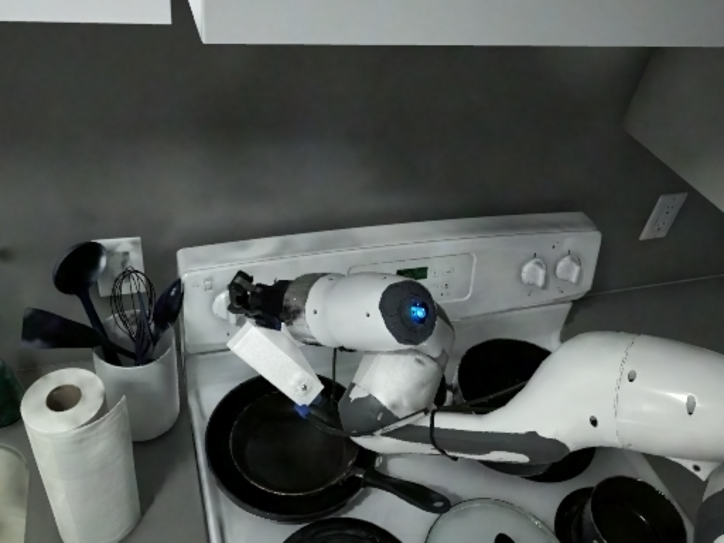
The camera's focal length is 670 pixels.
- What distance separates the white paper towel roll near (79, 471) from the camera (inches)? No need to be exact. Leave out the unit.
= 31
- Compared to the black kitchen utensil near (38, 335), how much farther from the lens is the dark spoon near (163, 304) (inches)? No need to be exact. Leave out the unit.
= 6
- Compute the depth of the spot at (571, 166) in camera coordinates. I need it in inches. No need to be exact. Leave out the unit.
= 47
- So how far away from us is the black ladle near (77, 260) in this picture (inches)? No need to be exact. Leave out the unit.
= 38
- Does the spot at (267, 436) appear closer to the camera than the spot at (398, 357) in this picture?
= No
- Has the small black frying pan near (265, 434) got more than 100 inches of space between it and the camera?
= No
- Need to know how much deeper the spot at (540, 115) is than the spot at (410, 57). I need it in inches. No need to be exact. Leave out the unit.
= 6
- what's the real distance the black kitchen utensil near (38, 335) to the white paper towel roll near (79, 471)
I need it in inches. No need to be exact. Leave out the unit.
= 7
